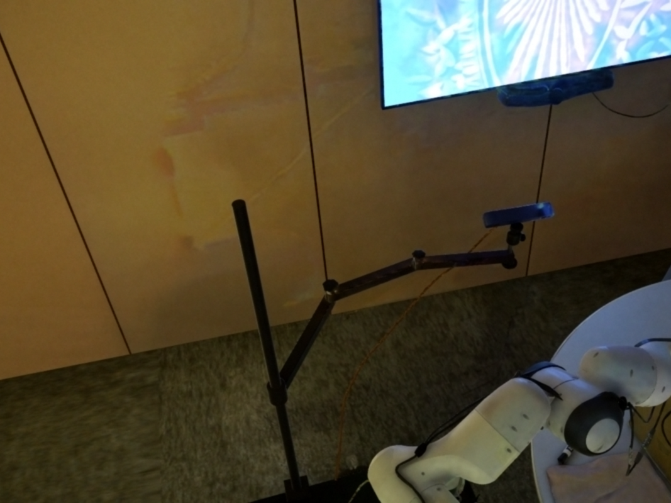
> What's the 3D distance point (209, 124) to point (499, 320) in meters?
1.50 metres.
> Can you tell me which is farther away, point (499, 320) or point (629, 320)?
Point (499, 320).
> I'm trying to tell which is farther from the camera, point (185, 231) or point (662, 319).
Point (185, 231).
> Where along the depth axis is point (209, 124), counting from the camera in meters?
2.44 metres.
> depth from camera for point (163, 187)
Give it in meters.
2.57 metres.
> how far away is point (211, 364) from the camera in this shot
Give it in meters.
3.02 metres.
